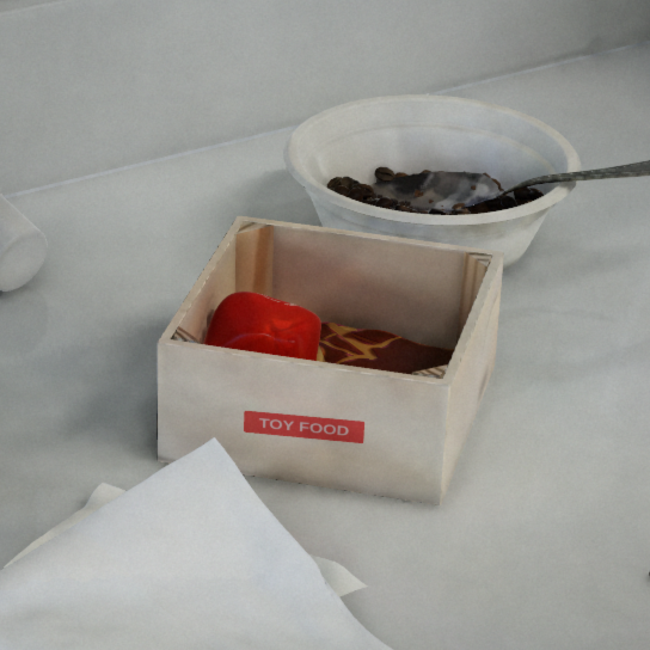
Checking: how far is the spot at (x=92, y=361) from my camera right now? 1.21 m
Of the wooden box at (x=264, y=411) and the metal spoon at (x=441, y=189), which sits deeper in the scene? The metal spoon
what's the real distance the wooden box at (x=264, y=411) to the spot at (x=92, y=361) 0.14 m
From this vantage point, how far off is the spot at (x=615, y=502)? 1.12 m
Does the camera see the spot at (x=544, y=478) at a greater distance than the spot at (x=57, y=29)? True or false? False
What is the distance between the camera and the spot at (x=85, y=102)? 1.37 m
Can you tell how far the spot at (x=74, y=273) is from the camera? 1.29 m
